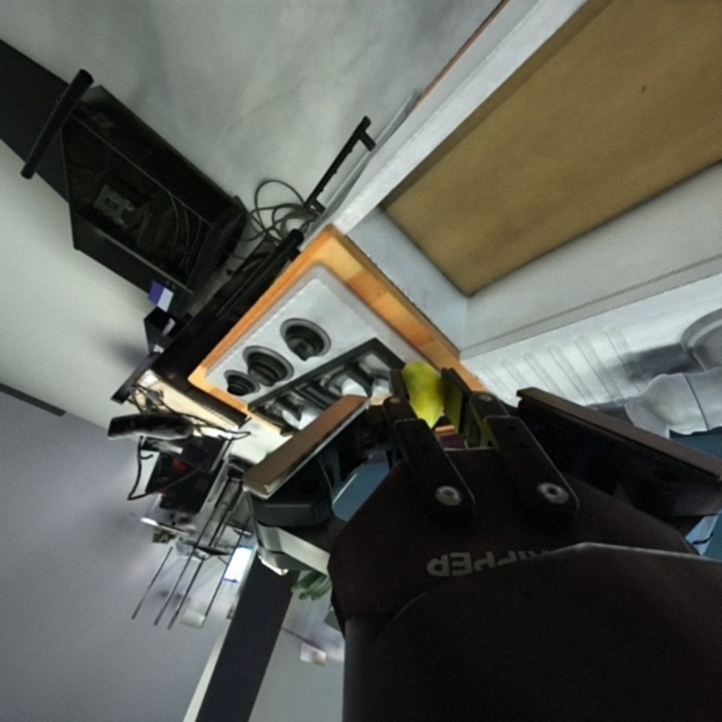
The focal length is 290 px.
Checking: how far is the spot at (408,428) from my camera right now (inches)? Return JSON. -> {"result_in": 3.8}
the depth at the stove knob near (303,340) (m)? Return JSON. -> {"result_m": 0.253}
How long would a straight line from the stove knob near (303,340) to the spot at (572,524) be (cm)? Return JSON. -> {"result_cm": 21.8}
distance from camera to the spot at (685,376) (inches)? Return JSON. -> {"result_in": 6.6}
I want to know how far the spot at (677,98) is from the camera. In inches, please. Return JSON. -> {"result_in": 6.8}
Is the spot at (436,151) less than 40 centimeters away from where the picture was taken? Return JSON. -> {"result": true}
